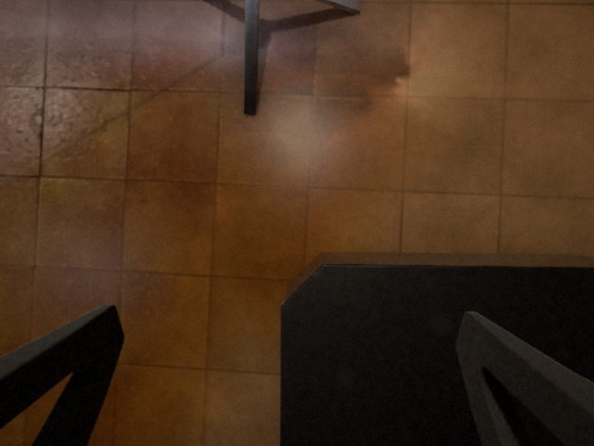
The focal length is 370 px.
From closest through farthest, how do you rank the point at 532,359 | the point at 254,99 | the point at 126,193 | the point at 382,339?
the point at 532,359, the point at 382,339, the point at 254,99, the point at 126,193

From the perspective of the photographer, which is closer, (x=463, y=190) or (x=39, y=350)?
(x=39, y=350)

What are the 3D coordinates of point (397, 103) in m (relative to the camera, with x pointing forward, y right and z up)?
(0.774, 0.211, 0.251)

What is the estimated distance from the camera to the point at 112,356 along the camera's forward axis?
107mm

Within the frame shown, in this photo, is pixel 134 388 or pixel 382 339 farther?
pixel 134 388

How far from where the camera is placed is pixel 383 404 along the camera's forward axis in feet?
1.783

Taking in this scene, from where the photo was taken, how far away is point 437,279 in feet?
1.761

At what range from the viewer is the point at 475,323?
9.8 cm

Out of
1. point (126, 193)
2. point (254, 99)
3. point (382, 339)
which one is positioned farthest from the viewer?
point (126, 193)

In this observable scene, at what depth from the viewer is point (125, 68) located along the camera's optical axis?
80.7 cm

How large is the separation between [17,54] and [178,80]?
37.3cm

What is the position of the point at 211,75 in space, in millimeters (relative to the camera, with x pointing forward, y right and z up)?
(796, -184, 318)

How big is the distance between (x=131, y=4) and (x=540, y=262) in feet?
3.103

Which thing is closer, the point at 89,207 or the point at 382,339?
the point at 382,339

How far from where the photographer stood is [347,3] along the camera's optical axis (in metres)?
0.742

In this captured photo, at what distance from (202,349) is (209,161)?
0.404 m

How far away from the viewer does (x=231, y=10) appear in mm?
792

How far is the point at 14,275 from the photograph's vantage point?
827 millimetres

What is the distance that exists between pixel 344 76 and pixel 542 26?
416 mm

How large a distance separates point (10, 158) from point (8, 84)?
165mm

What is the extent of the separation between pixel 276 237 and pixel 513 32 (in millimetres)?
648

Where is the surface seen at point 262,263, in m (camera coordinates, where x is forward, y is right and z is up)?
(0.795, -0.073, -0.086)

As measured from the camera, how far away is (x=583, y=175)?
75.5cm
